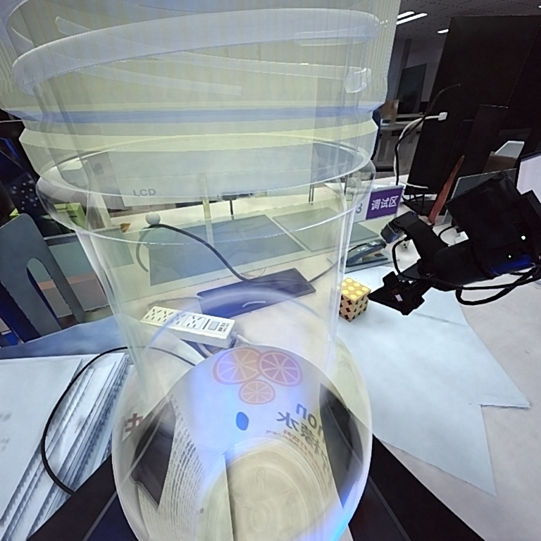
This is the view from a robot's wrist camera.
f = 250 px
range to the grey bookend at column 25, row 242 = 401 mm
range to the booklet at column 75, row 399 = 312 mm
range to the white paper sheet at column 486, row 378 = 408 mm
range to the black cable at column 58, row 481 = 241 mm
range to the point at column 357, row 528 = 68 mm
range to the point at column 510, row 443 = 332 mm
